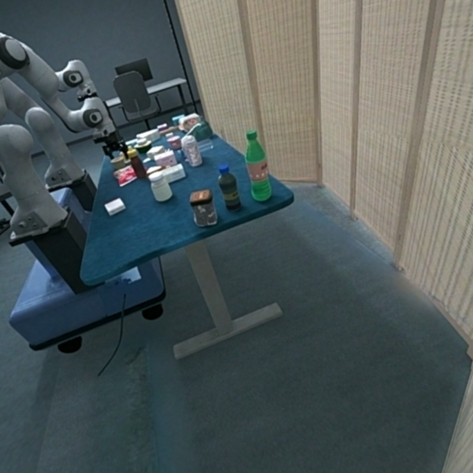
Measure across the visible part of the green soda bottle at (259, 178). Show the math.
Actual span ~ 19.6 cm
Opposite edges: (252, 139), (264, 200)
Span in the image = sqrt((264 - 252)**2 + (200 - 139)**2) = 62 px
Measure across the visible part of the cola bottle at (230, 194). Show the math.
Actual span ~ 12.5 cm
Opposite edges: (225, 173), (235, 210)
Span in the image = sqrt((235 - 225)**2 + (210 - 173)**2) = 38 px
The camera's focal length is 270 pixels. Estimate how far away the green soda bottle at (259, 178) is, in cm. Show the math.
Distance = focal length * actual span / span in the image = 270 * 19.6 / 62 = 85.4 cm
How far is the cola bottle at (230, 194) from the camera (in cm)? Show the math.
Distance = focal length * actual span / span in the image = 270 * 12.5 / 38 = 88.8 cm
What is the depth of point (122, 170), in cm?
140.3
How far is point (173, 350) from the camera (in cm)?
136.6
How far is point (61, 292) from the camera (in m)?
1.326
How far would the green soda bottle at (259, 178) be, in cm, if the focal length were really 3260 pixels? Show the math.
Distance = focal length * actual span / span in the image = 3260 * 19.6 / 62 = 1030.6 cm
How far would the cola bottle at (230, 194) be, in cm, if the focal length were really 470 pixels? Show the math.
Distance = focal length * actual span / span in the image = 470 * 12.5 / 38 = 154.6 cm
